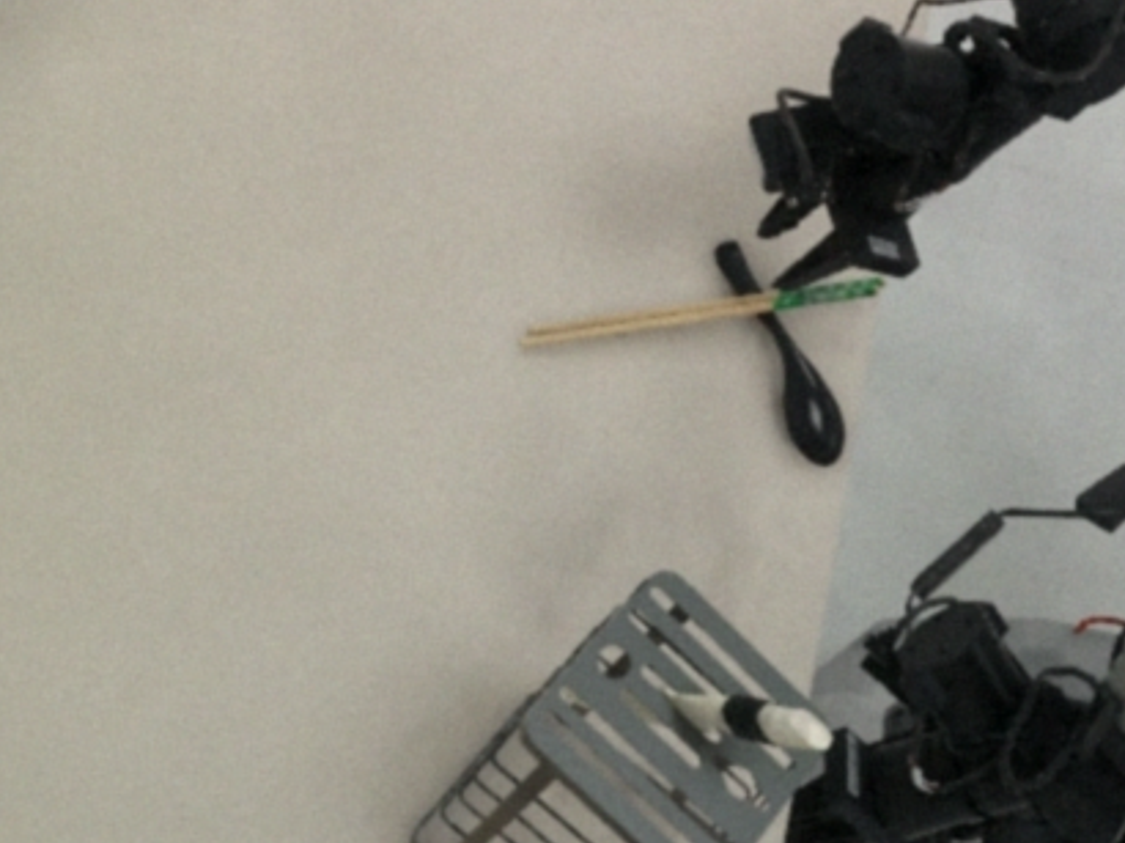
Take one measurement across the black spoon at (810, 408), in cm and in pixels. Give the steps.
Actual size ≈ 8.5 cm
Endpoints: (791, 337), (827, 466)
Apparent size = √((827 - 791)² + (466 - 337)²) = 134 px
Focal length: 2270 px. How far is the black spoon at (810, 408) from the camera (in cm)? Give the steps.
Depth = focal length · actual size / apparent size = 2270 · 8.5 / 134 = 144.0 cm
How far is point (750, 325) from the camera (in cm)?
147.0
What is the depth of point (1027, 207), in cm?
263.7
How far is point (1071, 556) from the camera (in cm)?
241.7
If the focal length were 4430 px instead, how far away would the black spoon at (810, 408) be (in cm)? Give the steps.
Depth = focal length · actual size / apparent size = 4430 · 8.5 / 134 = 281.0 cm
